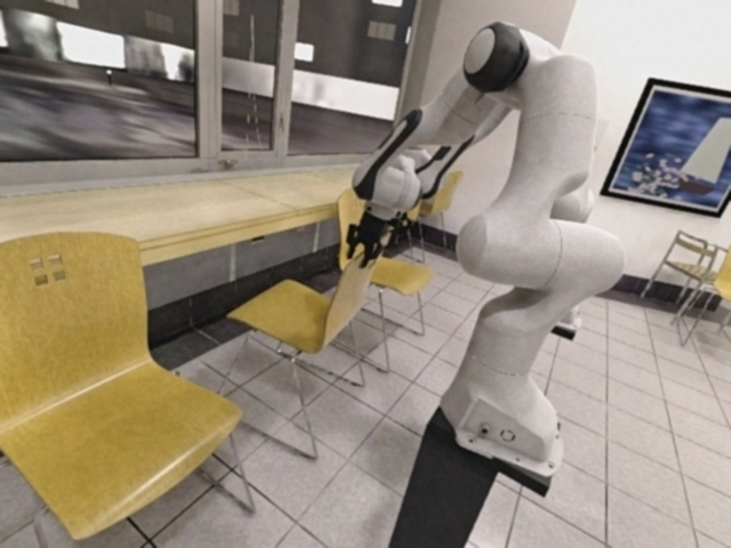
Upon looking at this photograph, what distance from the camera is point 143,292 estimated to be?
1095 millimetres

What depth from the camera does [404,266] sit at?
84.61 inches

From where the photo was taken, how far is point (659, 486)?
1601 mm

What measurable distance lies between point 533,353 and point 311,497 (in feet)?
3.45

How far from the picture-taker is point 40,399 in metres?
0.93

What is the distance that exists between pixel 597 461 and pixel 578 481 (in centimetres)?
18.8

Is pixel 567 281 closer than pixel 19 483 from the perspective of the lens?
Yes

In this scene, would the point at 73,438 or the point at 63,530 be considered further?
the point at 63,530

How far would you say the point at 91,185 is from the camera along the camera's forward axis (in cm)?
162.4

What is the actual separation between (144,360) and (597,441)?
6.381ft

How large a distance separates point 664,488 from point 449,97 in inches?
73.39

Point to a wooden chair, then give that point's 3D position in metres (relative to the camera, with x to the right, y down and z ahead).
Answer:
(278, 308), at (-0.347, 0.138, 1.506)

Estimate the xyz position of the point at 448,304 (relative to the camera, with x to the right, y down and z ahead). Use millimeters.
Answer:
(618, 226, 2834)

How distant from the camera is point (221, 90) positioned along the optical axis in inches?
81.18

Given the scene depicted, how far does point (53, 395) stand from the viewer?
952 mm

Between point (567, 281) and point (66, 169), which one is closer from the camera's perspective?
point (567, 281)

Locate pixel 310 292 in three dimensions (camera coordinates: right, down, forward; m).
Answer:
(-0.245, 0.083, 1.683)

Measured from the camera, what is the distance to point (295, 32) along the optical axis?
2.36m
